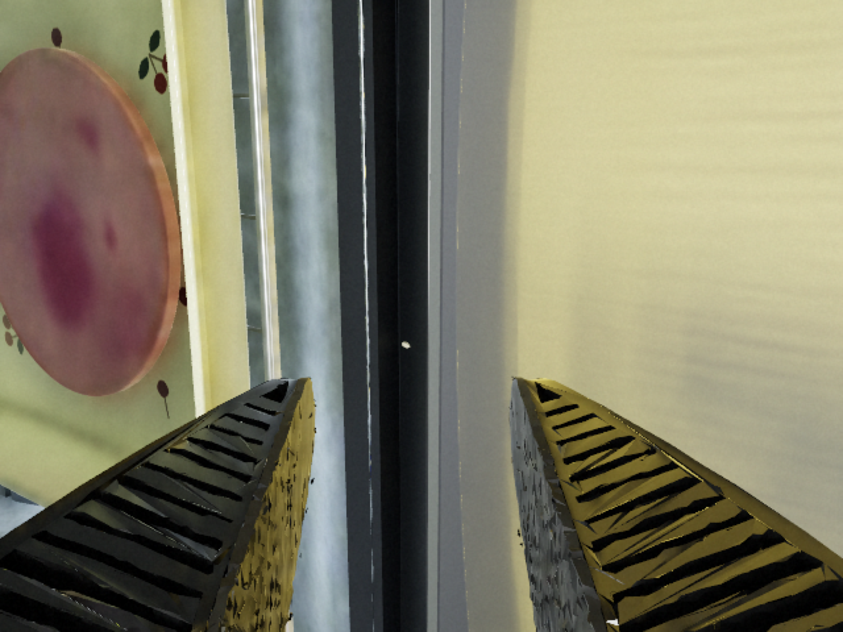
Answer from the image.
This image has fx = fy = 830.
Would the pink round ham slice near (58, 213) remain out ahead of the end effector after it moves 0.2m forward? Nope
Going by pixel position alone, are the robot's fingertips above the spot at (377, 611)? Yep
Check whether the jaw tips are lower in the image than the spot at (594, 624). Nope
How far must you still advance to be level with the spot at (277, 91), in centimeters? 11.2
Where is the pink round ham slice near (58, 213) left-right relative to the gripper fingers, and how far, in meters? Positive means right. -0.090
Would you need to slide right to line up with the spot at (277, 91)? Nope
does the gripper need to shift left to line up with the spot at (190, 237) Yep
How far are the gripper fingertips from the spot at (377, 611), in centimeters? 11.4
